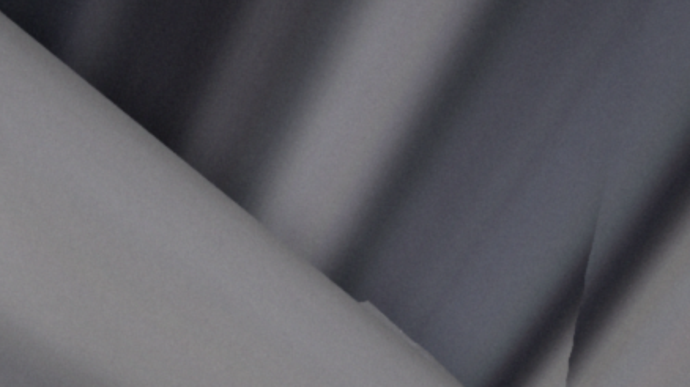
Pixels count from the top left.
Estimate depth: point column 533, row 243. 3.6 in.
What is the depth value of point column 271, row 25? 2.9 in.
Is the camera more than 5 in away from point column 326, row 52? No.
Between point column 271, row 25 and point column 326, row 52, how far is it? 0.2 in.
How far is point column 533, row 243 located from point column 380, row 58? 1.0 in.
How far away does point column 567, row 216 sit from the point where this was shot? 3.6 in.
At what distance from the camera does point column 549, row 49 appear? 3.1 in.
